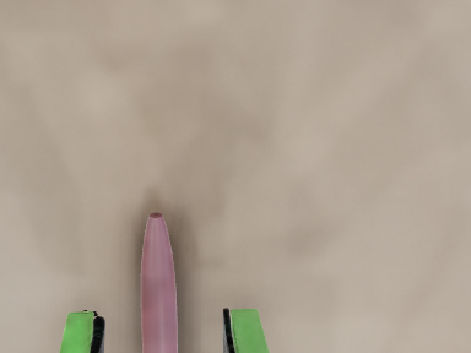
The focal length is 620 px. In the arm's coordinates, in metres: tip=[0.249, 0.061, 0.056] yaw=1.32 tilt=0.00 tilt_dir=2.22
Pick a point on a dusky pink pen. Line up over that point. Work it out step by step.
Dusky pink pen: at (153, 321)
Where the gripper would land: (163, 318)
Error right in the image ≈ -0.003 m
Error up in the image ≈ -0.001 m
Image right, in the arm's axes = (cos(yaw), sin(yaw)) = (cos(1.32), sin(1.32)) = (0.248, 0.969)
Image up, in the arm's axes = (-sin(yaw), cos(yaw)) = (-0.969, 0.248)
Move = error right * image right + error up * image up = -0.003 * (0.248, 0.969) + (-0.001) * (-0.969, 0.248) = (0.000, -0.003) m
New position = tip + move = (0.249, 0.061) + (0.000, -0.003) = (0.249, 0.058) m
Length of the move = sqrt(0.000^2 + (-0.003)^2) = 0.003 m
Lined up to begin with (within 0.02 m)? 0.003 < 0.02, so yes
